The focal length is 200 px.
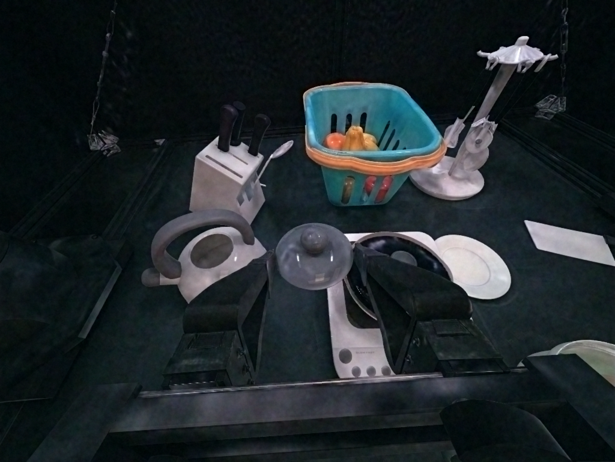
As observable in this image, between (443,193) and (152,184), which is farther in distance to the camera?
(152,184)

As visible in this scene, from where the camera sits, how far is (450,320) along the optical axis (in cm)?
7.3

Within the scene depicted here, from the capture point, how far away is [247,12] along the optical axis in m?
0.37

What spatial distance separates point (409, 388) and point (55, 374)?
1.113 ft

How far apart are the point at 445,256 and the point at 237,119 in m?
0.34

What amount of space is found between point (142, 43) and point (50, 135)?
10.59 inches

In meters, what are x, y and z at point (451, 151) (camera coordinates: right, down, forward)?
(0.338, -0.185, 0.469)

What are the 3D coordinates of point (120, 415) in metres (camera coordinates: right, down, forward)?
(-0.050, 0.050, 0.054)

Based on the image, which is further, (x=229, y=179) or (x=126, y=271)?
(x=126, y=271)

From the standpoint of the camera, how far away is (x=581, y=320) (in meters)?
0.24

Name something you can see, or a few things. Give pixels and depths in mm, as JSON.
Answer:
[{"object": "toy kitchen utensil", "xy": [483, 140], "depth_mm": 313}, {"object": "blue basket", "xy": [386, 104], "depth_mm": 397}, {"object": "kettle", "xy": [223, 259], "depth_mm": 307}]

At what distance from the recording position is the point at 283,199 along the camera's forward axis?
389mm

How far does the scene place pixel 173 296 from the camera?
276mm

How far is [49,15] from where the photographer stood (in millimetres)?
351

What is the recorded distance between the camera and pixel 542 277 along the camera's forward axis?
276mm

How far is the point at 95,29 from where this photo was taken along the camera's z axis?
36.9 centimetres

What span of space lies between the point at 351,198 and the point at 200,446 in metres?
0.32

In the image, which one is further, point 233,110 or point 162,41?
point 162,41
